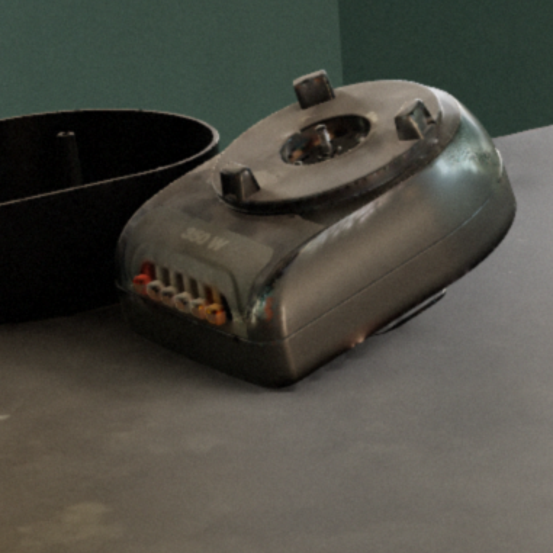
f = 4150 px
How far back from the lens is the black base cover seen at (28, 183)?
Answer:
2.10 m
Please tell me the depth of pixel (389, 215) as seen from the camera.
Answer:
1.86 m
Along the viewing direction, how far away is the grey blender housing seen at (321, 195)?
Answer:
1.86 m
